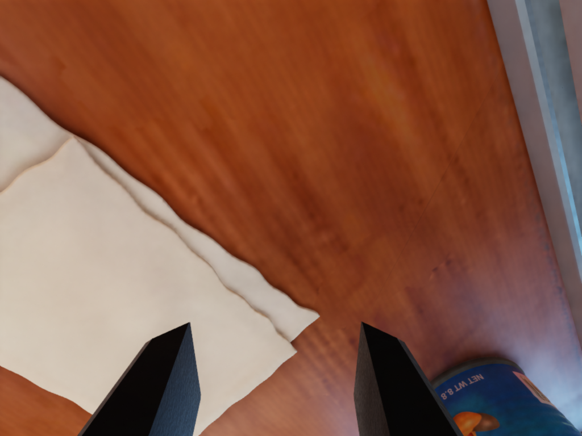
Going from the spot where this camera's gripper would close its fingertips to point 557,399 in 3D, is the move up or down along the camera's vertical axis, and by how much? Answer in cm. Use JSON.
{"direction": "down", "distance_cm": 6.3}

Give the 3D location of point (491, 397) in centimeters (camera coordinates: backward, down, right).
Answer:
(-16.5, 7.3, 8.2)

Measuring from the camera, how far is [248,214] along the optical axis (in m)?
0.124

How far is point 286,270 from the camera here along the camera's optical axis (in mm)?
136

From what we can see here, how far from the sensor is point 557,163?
0.418ft

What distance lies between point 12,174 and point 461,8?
0.126 metres

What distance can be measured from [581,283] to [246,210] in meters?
0.135

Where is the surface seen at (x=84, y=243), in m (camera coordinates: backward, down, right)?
(-0.111, 0.007, -0.057)

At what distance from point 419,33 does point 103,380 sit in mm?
144

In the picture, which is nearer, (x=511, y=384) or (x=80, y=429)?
(x=80, y=429)

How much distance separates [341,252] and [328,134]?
0.042m

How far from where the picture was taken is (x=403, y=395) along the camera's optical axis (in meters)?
0.072

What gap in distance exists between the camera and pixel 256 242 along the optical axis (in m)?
0.129

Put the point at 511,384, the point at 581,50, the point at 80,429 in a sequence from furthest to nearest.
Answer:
the point at 511,384 > the point at 80,429 > the point at 581,50

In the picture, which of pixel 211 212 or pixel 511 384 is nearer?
pixel 211 212

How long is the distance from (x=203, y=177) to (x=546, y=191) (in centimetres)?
11.7

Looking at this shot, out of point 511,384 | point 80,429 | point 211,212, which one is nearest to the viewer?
point 211,212

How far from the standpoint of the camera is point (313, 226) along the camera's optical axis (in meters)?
0.131

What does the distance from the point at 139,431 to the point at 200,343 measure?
7.0 centimetres

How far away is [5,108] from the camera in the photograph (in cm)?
9.4

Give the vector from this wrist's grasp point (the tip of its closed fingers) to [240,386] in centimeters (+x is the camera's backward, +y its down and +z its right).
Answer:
(-5.1, 2.8, -1.5)

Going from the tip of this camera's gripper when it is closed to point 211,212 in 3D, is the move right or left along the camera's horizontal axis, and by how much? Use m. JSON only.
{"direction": "left", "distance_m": 0.020}

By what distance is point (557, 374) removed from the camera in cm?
20.4

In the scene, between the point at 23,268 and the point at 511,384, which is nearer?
the point at 23,268

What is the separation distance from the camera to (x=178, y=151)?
11.0cm

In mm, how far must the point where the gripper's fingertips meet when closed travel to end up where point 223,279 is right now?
39

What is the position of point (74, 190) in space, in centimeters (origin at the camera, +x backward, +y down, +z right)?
(-10.4, -0.7, -5.6)
